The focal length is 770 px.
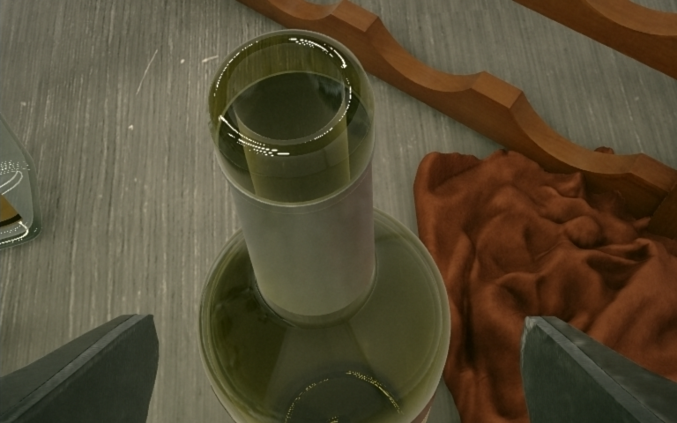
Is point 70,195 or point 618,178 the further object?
point 70,195

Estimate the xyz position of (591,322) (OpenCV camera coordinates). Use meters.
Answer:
(0.120, 0.053, 0.366)

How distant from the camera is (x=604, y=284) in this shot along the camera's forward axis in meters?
0.38

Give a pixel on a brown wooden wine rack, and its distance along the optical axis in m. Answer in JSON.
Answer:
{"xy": [501, 103], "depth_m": 0.423}

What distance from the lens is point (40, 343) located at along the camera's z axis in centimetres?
41.4

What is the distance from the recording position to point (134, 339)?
0.14 metres

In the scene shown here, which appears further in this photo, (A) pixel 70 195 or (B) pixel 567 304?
(A) pixel 70 195

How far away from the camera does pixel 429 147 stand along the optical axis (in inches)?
18.13

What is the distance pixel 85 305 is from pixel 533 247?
0.25 meters

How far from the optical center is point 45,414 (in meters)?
0.10

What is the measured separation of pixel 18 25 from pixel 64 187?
0.13m

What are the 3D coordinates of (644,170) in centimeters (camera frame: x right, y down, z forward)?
(15.9, -2.1, 40.1)

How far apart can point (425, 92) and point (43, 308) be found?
24.9cm

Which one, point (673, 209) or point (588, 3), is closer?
point (588, 3)

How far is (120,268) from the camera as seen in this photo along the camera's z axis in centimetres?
43.2

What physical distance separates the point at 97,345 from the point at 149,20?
1.402 ft

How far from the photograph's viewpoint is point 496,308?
373 millimetres

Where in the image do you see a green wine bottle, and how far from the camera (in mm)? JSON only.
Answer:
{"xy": [299, 321], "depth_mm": 186}

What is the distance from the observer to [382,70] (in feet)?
1.54
